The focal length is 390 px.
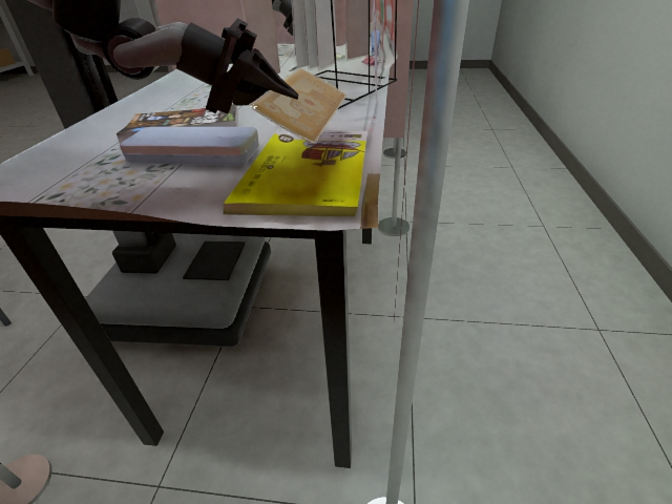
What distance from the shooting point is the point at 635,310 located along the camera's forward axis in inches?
51.56

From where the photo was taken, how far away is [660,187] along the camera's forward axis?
1426mm

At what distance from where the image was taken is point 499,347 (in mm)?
1211

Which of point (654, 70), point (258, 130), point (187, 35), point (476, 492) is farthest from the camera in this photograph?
point (654, 70)

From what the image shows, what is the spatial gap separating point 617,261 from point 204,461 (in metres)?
1.597

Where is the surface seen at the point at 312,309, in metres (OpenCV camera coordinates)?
(-0.083, 0.202, 1.372)

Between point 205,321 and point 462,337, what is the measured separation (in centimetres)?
79.6

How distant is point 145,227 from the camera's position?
57.3cm

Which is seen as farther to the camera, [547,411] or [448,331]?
[448,331]

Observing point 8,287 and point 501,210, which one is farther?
point 501,210

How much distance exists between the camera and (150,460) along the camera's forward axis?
0.975 meters

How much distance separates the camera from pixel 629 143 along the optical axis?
1.625m

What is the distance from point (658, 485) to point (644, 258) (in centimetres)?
89.6

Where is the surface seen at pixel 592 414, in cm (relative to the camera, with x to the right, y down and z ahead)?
(67.7, 42.8, 102.6)

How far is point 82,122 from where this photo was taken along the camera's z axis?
78.6 cm

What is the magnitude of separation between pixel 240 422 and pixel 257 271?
517 mm

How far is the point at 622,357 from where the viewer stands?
116.3 cm
